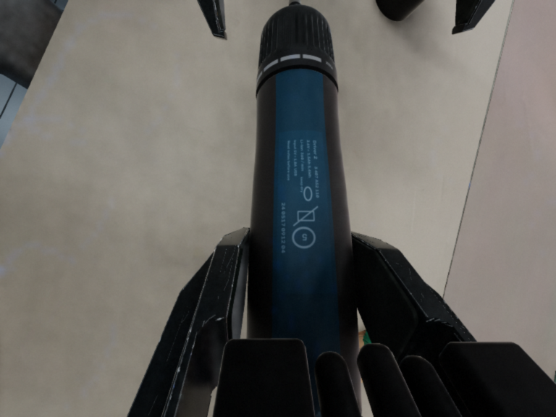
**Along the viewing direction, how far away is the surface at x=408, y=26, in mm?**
246 millimeters

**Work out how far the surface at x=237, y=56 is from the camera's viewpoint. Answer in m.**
0.189 meters

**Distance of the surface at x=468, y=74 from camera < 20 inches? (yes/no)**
Yes

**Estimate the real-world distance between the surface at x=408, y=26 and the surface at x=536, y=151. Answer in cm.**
25.8 centimeters

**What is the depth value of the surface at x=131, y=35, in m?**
0.166 meters

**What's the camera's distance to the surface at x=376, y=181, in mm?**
232 millimeters

